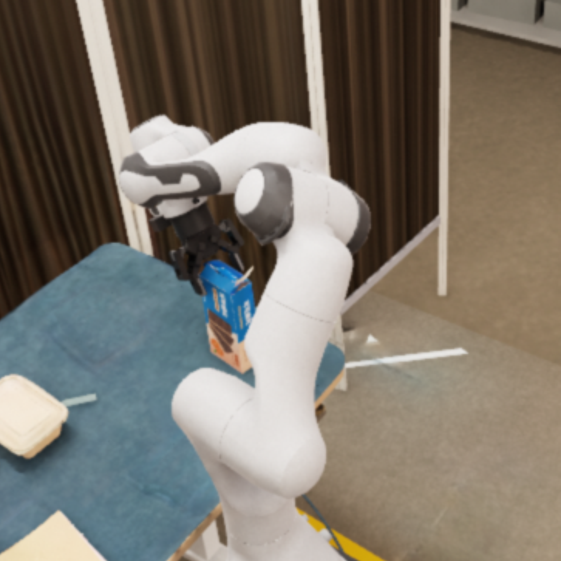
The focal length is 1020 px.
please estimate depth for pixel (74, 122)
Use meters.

2.46 m

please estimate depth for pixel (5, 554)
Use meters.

1.78 m

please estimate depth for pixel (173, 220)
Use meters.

1.90 m

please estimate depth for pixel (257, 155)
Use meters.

1.55 m

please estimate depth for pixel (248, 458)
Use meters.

1.42 m

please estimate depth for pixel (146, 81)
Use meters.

2.41 m

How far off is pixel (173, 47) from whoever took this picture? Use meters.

2.34 m

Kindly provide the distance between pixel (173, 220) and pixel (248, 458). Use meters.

0.62 m

